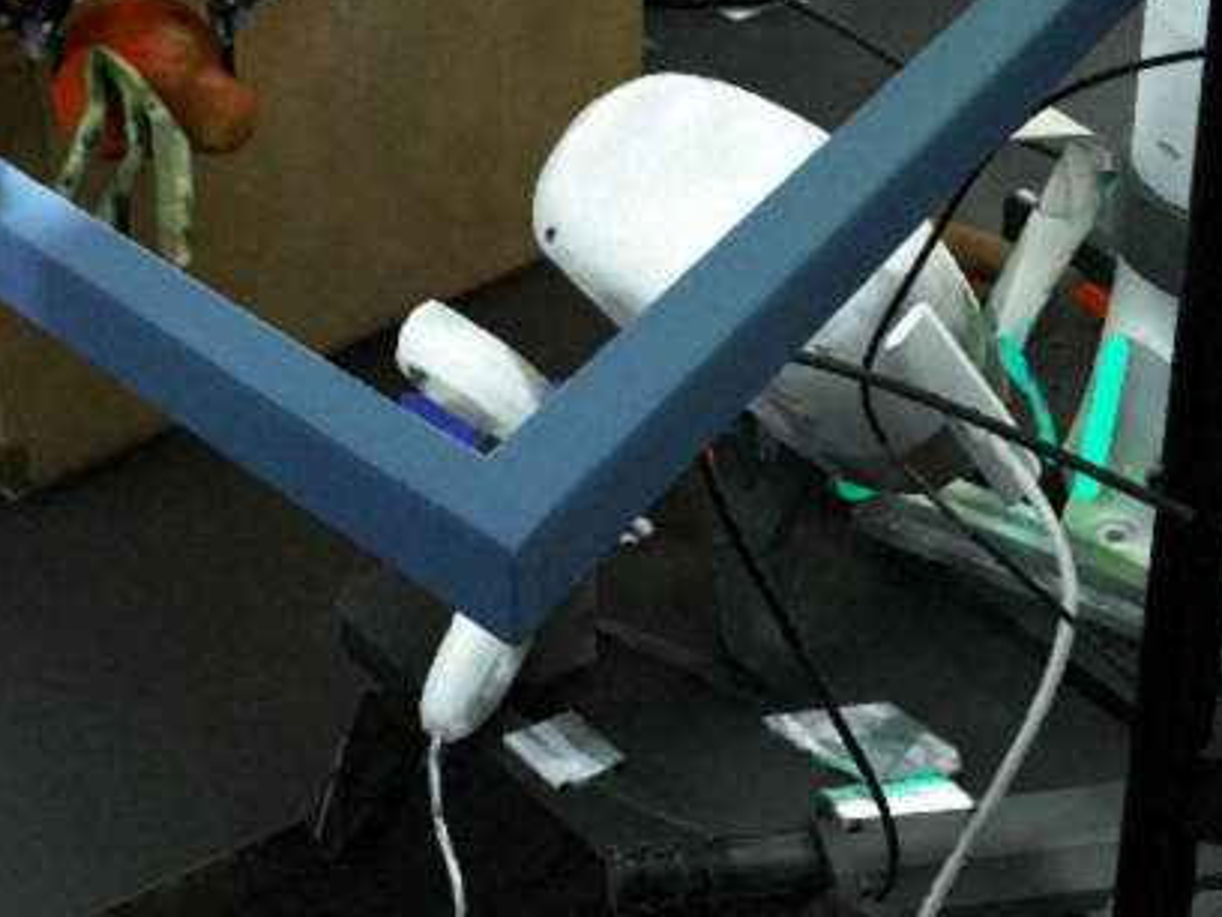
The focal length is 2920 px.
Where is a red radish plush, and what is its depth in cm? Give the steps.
Pixel: (124, 91)
Edges: (57, 72), (222, 155)
Apparent span = sqrt((222 - 57)**2 + (155 - 72)**2) = 185 px
True span ~ 8.4 cm
Distance from the camera = focal length * true span / apparent span = 2920 * 8.4 / 185 = 132.6 cm
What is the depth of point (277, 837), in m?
1.30
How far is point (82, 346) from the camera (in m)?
0.55
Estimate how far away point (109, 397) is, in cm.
154.0
